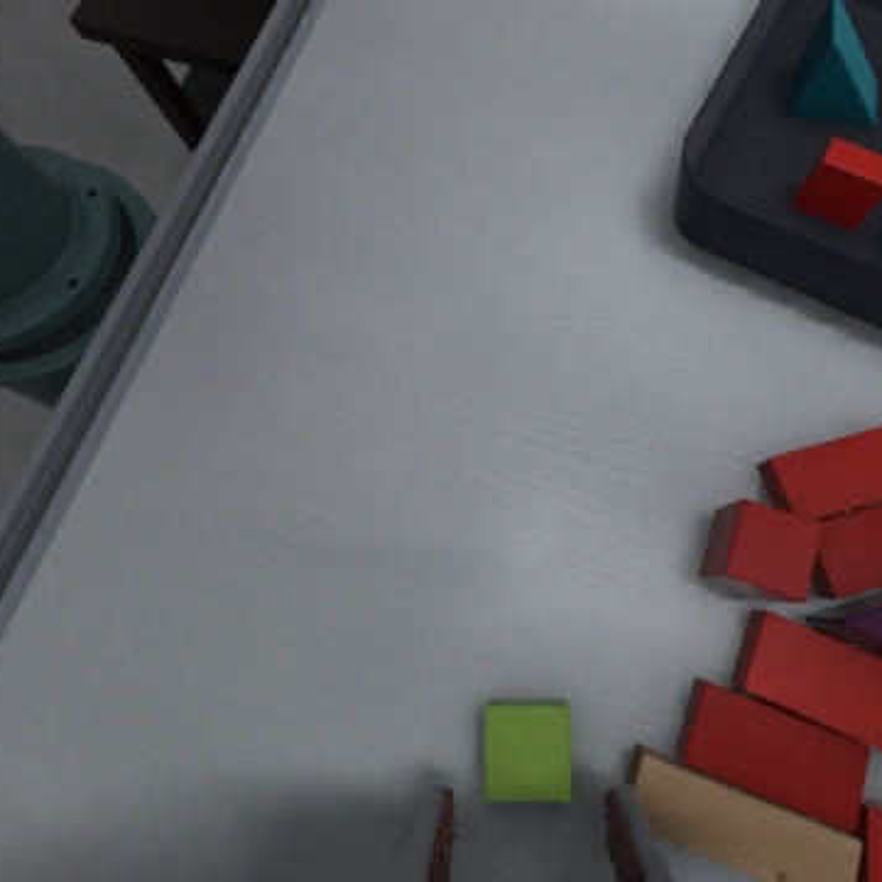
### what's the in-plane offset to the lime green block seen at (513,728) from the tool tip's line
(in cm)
left: 0.5 centimeters and up: 1.8 centimeters

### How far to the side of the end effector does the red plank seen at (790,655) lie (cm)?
right: 9.4 centimeters

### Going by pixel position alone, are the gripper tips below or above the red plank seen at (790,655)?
below

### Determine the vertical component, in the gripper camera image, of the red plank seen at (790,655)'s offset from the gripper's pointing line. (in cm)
up: 4.1 centimeters

